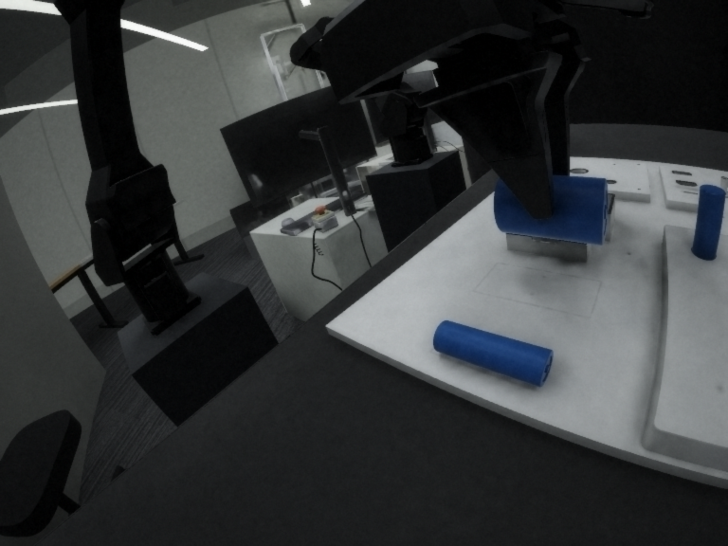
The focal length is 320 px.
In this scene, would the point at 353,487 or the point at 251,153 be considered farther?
the point at 251,153

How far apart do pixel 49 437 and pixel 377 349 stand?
1.091 meters

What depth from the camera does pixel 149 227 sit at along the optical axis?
0.240 metres

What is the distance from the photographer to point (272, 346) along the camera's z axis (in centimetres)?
32.2

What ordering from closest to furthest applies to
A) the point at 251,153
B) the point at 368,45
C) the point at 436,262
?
the point at 368,45 → the point at 436,262 → the point at 251,153

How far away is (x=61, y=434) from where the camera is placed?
523 millimetres

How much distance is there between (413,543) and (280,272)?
1.452 m

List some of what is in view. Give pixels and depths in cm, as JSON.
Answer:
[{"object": "blue peg", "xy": [708, 221], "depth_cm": 9.0}, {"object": "stool", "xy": [56, 445], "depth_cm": 48.3}, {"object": "blue rod", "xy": [510, 357], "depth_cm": 10.7}, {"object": "emergency stop button", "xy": [319, 221], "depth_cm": 107.5}, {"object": "keyboard", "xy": [294, 228], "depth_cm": 118.7}, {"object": "monitor", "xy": [275, 144], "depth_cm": 121.0}]

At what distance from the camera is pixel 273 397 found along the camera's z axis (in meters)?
0.152

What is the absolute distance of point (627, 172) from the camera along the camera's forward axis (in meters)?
0.232

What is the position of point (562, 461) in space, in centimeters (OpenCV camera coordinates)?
(6.7, 6.4, 8.0)

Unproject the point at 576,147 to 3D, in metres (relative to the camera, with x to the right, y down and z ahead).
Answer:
(0.341, -0.201, 0.405)

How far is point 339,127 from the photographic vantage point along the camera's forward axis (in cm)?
127.5

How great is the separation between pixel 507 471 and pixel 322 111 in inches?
54.73

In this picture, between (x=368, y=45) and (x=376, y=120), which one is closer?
(x=368, y=45)

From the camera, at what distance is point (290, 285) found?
4.793 feet

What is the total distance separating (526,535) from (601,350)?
0.262ft

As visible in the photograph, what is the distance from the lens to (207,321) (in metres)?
0.265
